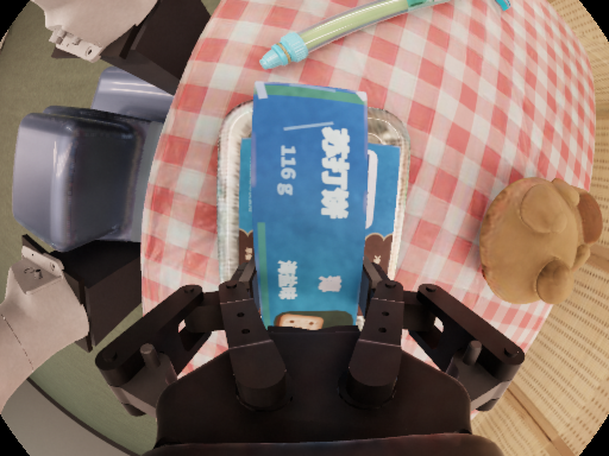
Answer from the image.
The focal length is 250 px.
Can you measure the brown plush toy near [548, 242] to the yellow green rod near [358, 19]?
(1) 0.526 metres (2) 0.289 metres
2
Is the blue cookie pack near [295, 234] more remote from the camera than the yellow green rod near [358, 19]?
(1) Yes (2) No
2
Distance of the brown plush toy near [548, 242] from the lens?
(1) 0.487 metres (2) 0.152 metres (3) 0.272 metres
2
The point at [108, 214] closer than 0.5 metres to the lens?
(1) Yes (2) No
1
